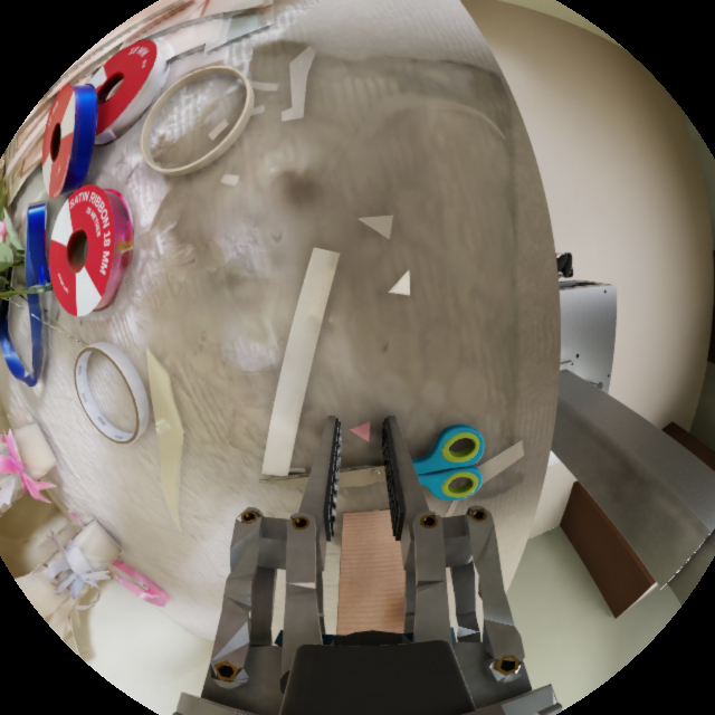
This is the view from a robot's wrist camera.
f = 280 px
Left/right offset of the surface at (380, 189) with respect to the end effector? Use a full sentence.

To be in line with the surface at (380, 189), the fingertips should slide 0.4 in to the right.

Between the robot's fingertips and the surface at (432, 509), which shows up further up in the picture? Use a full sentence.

The robot's fingertips are further up in the picture.

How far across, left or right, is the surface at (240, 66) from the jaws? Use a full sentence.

The sideways correction needed to align the end effector with the surface at (240, 66) is 3.0 in to the left.

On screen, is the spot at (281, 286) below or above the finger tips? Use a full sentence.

The spot at (281, 286) appears above the finger tips in the picture.

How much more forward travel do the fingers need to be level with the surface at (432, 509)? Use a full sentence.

Looking down the gripper's axis, the fingertips are behind the surface at (432, 509) by 0.2 in.

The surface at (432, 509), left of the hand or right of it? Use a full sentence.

Relative to the end effector, the surface at (432, 509) falls on the right.

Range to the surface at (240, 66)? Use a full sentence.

The camera sees the surface at (240, 66) at a depth of 3.8 in.

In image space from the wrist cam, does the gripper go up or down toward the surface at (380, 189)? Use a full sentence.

To point right at the surface at (380, 189), the image-frame shift for the gripper is up.

